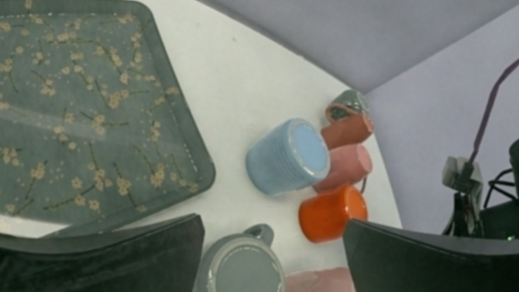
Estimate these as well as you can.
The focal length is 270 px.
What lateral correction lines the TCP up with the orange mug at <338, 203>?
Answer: The side-to-side move that centers the gripper on the orange mug at <338, 203> is 0.099 meters to the right.
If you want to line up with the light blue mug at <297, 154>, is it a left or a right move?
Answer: Relative to my fingers, the light blue mug at <297, 154> is on my right.
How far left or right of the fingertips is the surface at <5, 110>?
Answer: The horizontal offset in the image from the tool tip to the surface at <5, 110> is 0.271 meters to the left.
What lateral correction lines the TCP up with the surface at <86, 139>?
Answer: Measured left/right from the fingertips, the surface at <86, 139> sits 0.198 meters to the left.
